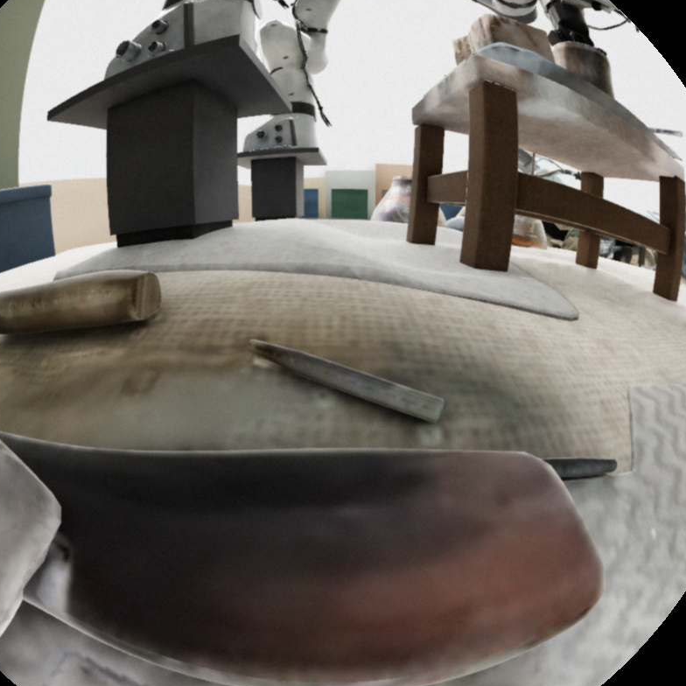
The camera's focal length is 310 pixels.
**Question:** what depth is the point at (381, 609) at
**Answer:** 37mm

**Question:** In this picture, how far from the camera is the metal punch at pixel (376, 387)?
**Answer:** 101mm

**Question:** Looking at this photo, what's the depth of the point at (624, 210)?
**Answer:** 294mm

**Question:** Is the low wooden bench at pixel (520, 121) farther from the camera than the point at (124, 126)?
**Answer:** yes

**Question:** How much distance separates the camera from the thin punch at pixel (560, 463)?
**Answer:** 82mm

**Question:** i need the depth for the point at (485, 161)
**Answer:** 263mm

